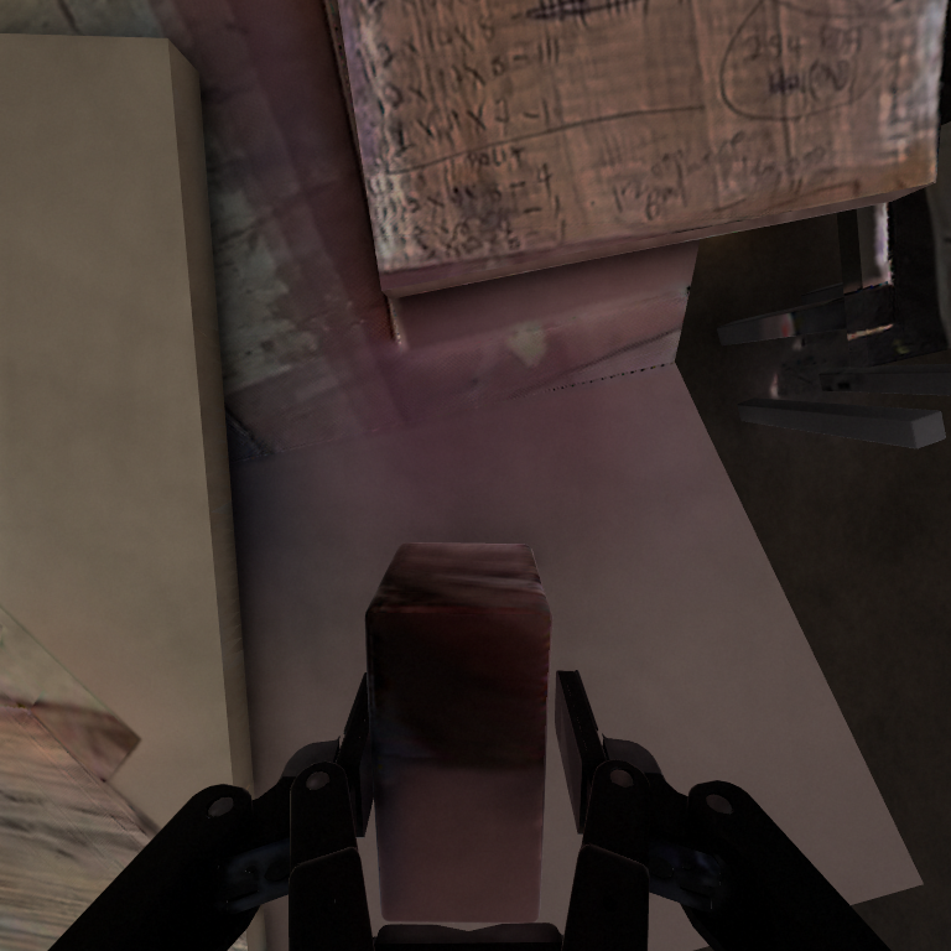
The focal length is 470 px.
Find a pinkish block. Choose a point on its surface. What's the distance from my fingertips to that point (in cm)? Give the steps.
Where the fingertips would meet: pixel (471, 692), depth ≈ 15.2 cm
Pinkish block: pixel (479, 798), depth ≈ 12.2 cm
Forward = object depth - fingertip depth = 12.2 - 15.2 = -3.0 cm
Right of the fingertips ≈ 0.2 cm
Down from the fingertips ≈ 1.4 cm
Distance = sqrt(forward^2 + right^2 + down^2) = sqrt((-3.0)^2 + 0.2^2 + 1.4^2) = 3.3 cm
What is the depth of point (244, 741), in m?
0.227
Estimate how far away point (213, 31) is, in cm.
17.3
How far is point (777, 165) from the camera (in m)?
0.165
